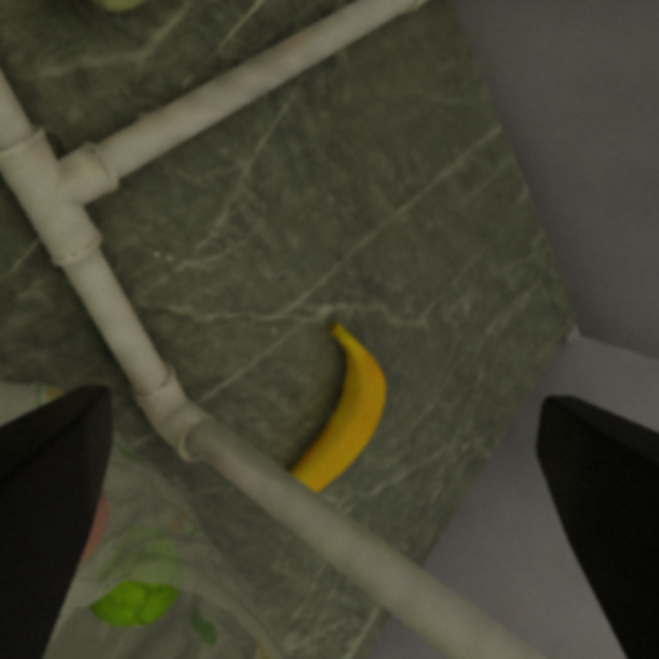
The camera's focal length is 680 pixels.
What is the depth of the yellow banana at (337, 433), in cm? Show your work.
Actual span ≈ 12.7 cm
Edge pixels: (323, 488), (362, 344)
Apparent span = √((362 − 323)² + (488 − 344)²) = 149 px
Depth = focal length × actual span / apparent span = 680 × 12.7 / 149 = 58.0 cm
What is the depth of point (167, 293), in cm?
48.1
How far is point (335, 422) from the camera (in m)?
0.598
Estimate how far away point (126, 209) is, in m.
0.448
